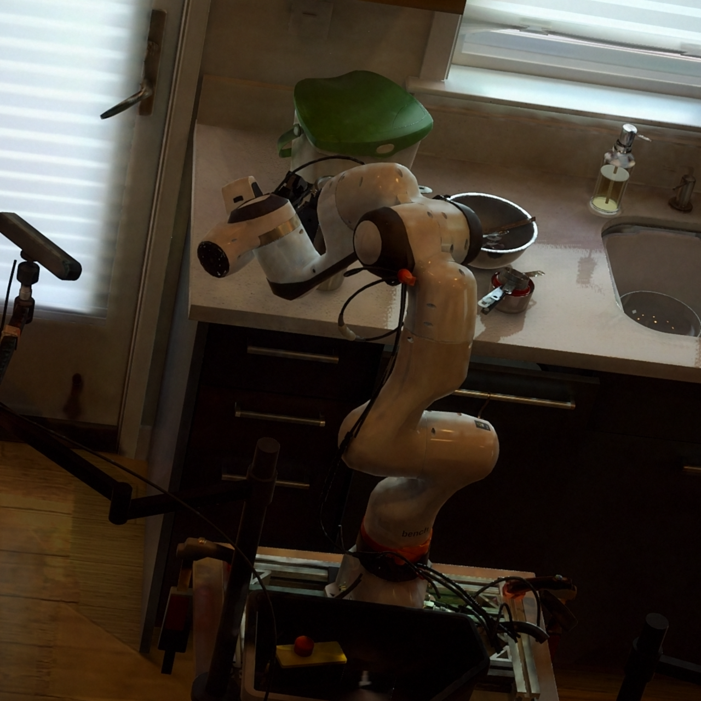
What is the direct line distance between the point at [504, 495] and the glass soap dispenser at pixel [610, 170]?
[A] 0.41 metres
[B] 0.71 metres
B
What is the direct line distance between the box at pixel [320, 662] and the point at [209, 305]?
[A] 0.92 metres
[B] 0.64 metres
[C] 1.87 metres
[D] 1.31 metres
A
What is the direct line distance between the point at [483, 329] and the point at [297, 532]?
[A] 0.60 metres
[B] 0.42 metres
A
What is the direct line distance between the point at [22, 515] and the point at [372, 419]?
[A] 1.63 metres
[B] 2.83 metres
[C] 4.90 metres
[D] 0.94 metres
A
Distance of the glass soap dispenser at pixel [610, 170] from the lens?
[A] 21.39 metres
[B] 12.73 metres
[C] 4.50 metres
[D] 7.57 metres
C
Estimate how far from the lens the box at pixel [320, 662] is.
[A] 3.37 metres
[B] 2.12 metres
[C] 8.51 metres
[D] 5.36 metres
A
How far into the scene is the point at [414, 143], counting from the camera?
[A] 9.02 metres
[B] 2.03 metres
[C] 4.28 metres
C
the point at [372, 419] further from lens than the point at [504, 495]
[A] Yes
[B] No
B
